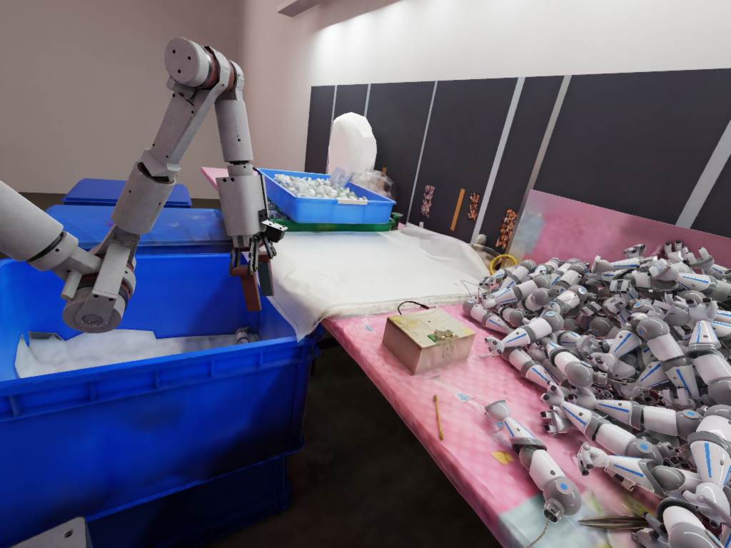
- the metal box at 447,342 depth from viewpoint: 53.2 centimeters.
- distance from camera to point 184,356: 56.0 centimeters.
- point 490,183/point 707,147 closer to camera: Point 707,147.
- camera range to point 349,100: 171.8 centimeters.
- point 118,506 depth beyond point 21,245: 21.4 centimeters.
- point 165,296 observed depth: 94.2 centimeters.
